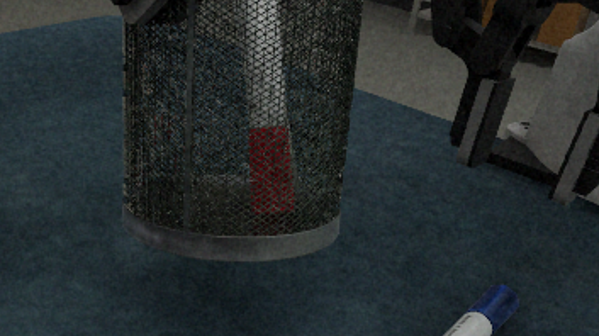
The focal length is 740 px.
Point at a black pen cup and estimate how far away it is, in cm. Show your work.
Pixel: (185, 229)
Endpoints: (123, 101), (350, 113)
Apparent size = sqrt((350 - 123)^2 + (113 - 101)^2) = 227 px
Physical size ≈ 7.8 cm
Depth = focal length * physical size / apparent size = 740 * 7.8 / 227 = 25.4 cm
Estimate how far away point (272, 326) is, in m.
0.33
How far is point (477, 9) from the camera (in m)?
0.31
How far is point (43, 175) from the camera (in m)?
0.43
